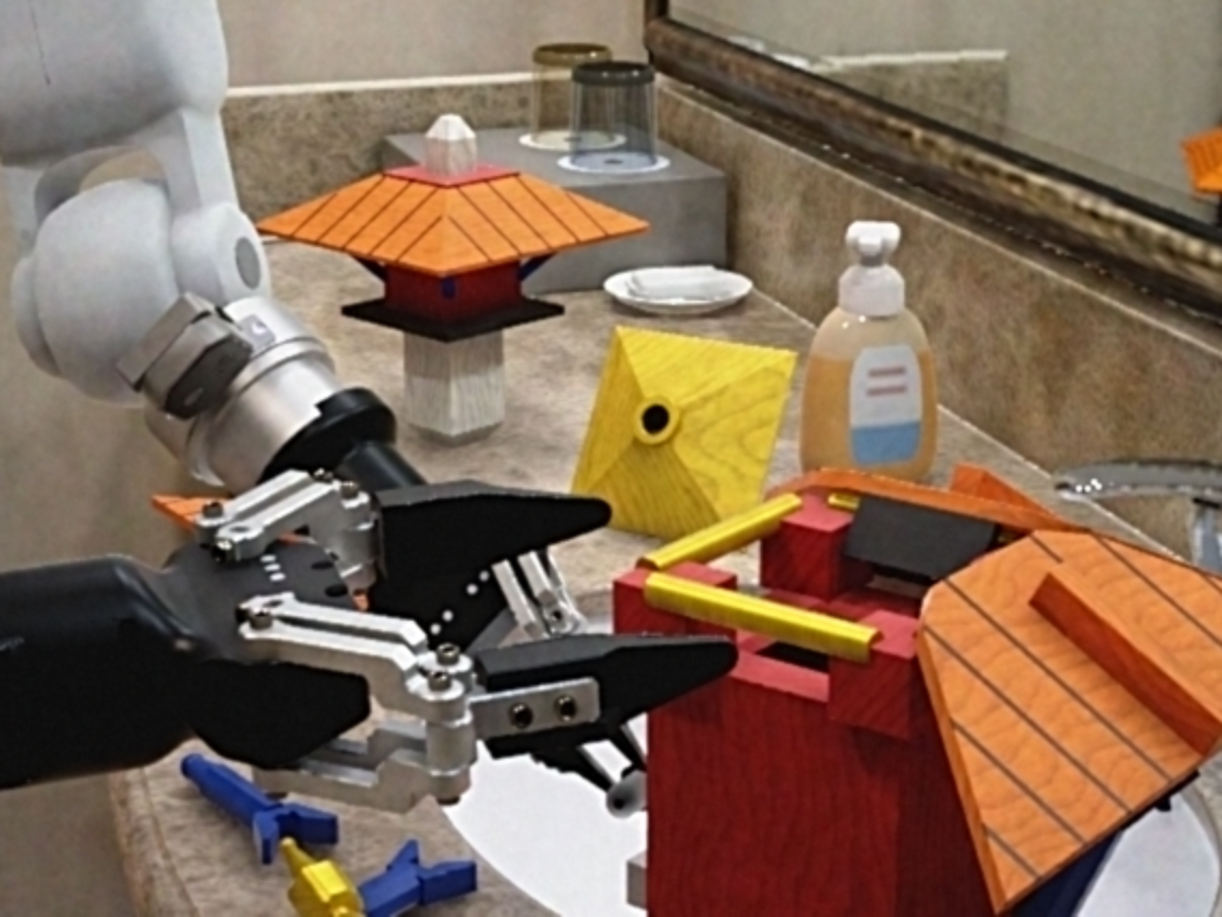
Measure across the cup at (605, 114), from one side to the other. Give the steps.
Physical span ≈ 6.6 cm
Edges: (571, 114), (657, 114)
Apparent span = 657 − 571 = 86 px
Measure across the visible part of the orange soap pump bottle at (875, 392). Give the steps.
Physical span ≈ 7.9 cm
Edges: (803, 388), (935, 397)
Apparent span = √((935 − 803)² + (397 − 388)²) = 132 px
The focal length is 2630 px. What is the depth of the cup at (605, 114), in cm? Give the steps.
Distance = focal length × physical span ÷ apparent span = 2630 × 6.6 ÷ 86 = 201.8 cm
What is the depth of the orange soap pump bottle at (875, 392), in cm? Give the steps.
Distance = focal length × physical span ÷ apparent span = 2630 × 7.9 ÷ 132 = 157.4 cm
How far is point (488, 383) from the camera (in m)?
1.624
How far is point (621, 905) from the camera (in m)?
1.319
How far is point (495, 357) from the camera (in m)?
1.624
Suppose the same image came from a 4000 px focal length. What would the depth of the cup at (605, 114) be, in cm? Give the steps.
Distance = focal length × physical span ÷ apparent span = 4000 × 6.6 ÷ 86 = 307.0 cm
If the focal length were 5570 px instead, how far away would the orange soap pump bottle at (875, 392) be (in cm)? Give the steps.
Distance = focal length × physical span ÷ apparent span = 5570 × 7.9 ÷ 132 = 333.4 cm
